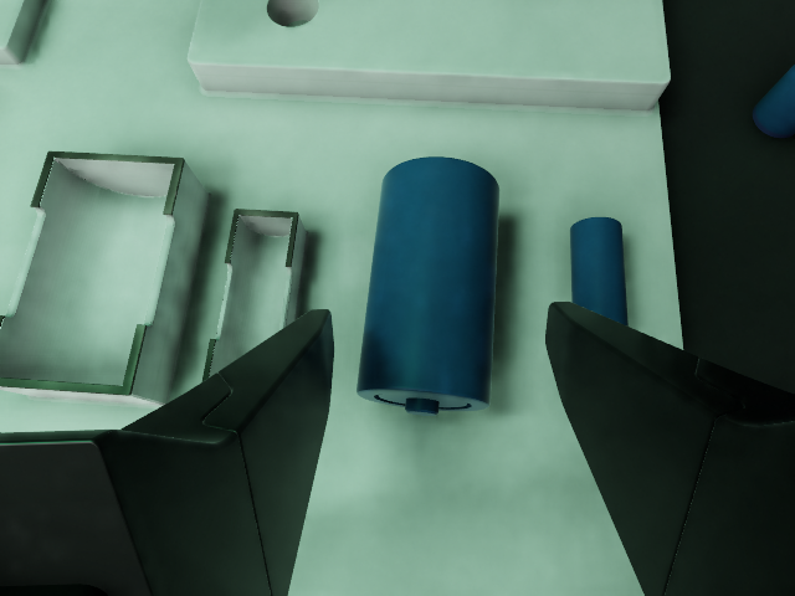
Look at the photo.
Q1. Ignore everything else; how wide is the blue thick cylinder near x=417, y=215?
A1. 0.031 meters

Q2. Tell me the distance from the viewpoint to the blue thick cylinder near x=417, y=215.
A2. 0.127 meters

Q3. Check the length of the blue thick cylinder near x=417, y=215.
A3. 0.063 meters

